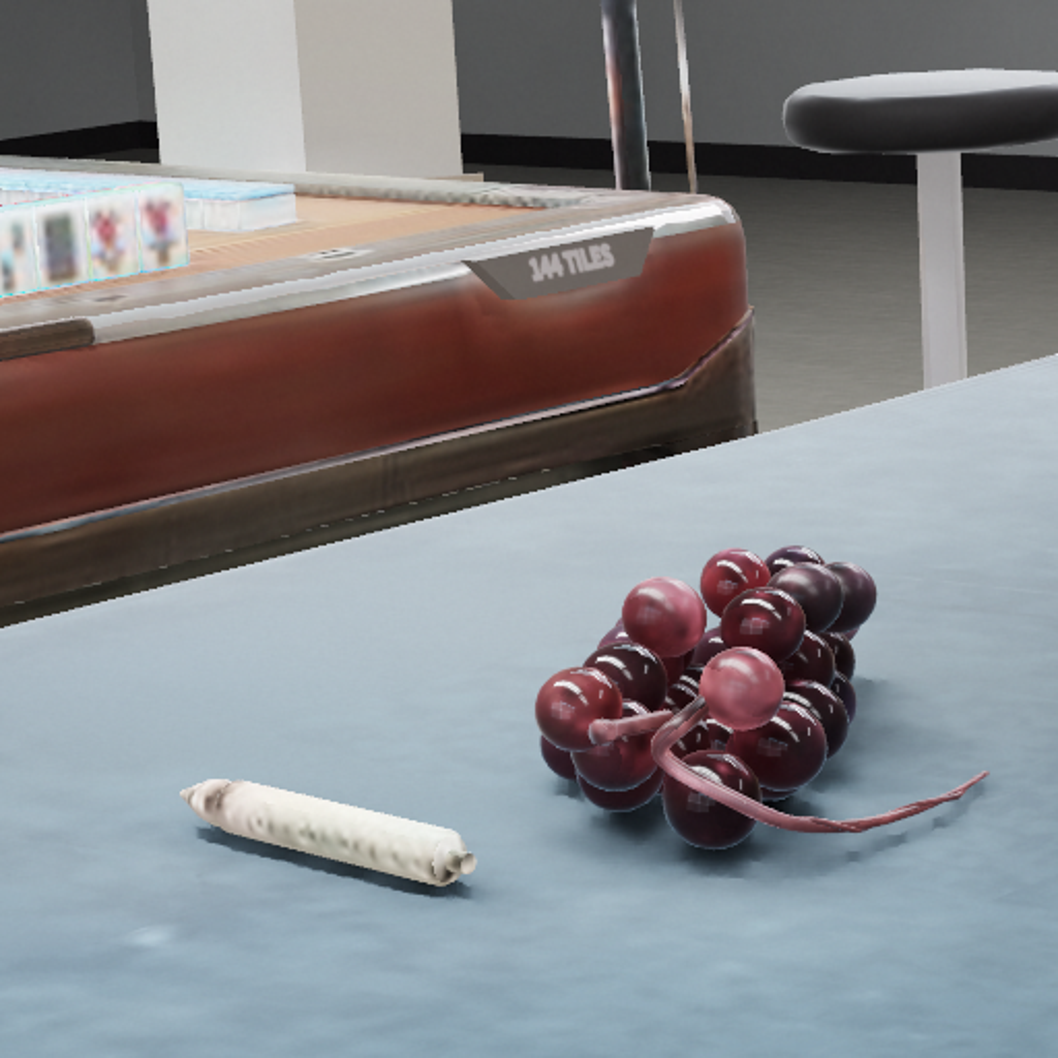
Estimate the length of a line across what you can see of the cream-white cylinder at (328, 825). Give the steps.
Real size ≈ 1.2 cm
Endpoints: (321, 855), (334, 801)
Size in pixels = √((334 − 321)² + (855 − 801)²) = 56 px
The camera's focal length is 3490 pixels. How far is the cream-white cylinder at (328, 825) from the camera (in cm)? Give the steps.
Depth = focal length × real size ÷ size in pixels = 3490 × 1.2 ÷ 56 = 74.8 cm
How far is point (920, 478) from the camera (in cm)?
117.2
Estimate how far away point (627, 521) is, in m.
1.132
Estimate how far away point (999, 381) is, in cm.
134.4
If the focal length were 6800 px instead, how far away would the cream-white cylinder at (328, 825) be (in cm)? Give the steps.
Depth = focal length × real size ÷ size in pixels = 6800 × 1.2 ÷ 56 = 145.7 cm
